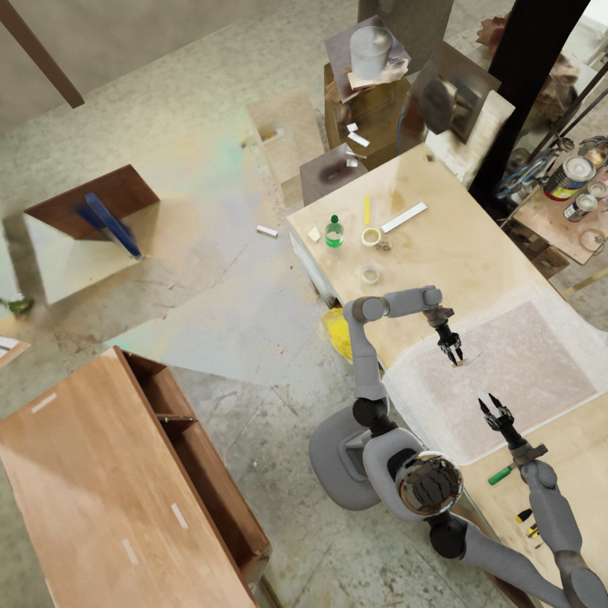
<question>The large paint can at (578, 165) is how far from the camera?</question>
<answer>184 cm</answer>
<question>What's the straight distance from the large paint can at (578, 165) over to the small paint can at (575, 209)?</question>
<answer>22 cm</answer>
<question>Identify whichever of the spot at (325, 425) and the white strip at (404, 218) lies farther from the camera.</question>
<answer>The spot at (325, 425)</answer>
